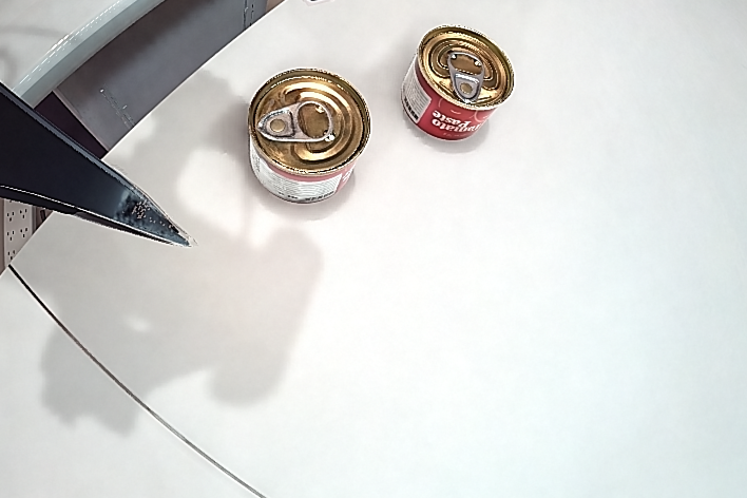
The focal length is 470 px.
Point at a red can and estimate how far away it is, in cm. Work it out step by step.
Pixel: (315, 149)
Opposite edges: (308, 68), (308, 203)
Size in pixels = 203 − 68 = 135 px
Real size ≈ 6.3 cm
Distance from the camera = focal length × real size / size in pixels = 470 × 6.3 / 135 = 21.9 cm
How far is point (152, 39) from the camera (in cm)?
49.8
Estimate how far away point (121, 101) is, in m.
0.527
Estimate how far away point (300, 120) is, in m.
0.202
